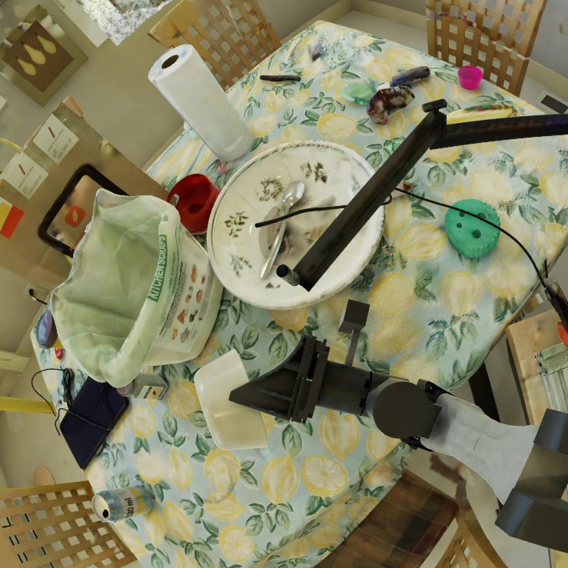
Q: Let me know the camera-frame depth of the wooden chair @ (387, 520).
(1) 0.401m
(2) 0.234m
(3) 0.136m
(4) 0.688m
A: (4) 0.688m
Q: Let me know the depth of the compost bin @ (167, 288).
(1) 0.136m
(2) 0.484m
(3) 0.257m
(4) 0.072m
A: (2) 0.484m
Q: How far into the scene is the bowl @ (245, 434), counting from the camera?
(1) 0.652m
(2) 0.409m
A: (2) 0.409m
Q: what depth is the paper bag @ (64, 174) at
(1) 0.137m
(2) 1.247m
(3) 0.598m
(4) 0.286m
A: (3) 0.598m
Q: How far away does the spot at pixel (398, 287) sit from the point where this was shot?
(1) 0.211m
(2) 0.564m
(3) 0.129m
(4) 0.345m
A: (2) 0.564m
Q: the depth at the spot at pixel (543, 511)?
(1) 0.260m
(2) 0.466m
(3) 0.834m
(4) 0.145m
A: (4) 0.145m
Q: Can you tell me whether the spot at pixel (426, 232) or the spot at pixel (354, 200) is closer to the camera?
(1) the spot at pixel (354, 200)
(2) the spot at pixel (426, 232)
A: (1) the spot at pixel (354, 200)
